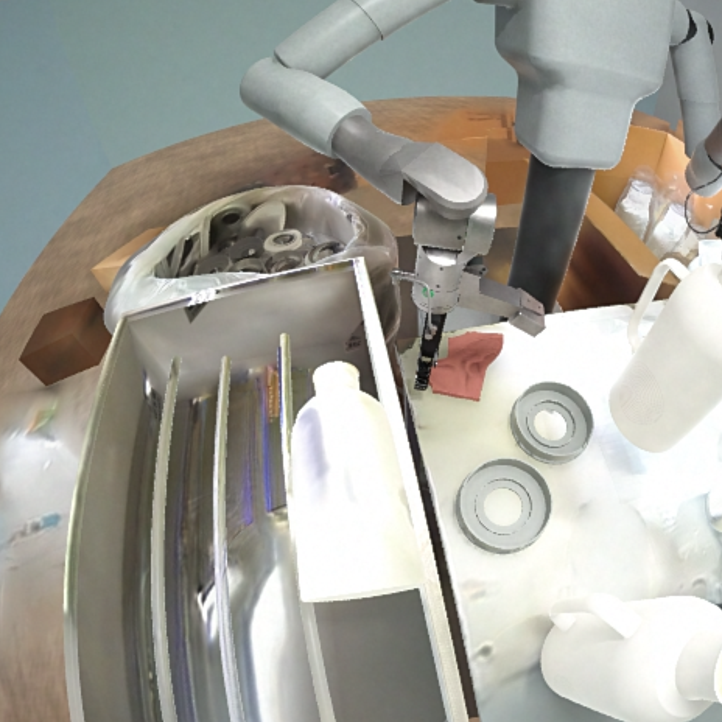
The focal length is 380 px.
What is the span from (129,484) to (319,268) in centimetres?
49.3

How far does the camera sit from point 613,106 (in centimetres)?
40.3

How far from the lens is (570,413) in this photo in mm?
512

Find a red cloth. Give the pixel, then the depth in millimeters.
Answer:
(466,350), 607 millimeters

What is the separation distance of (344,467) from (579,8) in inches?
25.32

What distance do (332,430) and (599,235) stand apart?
1.068 m

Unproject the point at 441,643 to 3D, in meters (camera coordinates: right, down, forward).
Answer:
(0.072, 0.260, 0.275)

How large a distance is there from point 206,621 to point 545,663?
1.596 feet

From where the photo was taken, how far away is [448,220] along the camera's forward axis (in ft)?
1.117

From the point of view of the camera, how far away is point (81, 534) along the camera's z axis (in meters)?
0.385

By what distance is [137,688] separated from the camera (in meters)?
0.346

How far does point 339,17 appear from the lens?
0.338 meters

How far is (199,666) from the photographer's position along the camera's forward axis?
1.346 feet

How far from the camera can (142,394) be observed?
2.098ft

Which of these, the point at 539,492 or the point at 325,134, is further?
the point at 539,492

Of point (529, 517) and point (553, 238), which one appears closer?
point (529, 517)

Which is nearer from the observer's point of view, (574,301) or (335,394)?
(335,394)

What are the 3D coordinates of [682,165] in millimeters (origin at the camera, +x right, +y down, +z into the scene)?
(1095, -685, 839)

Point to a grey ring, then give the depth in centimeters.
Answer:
[487, 483], 46.7 centimeters
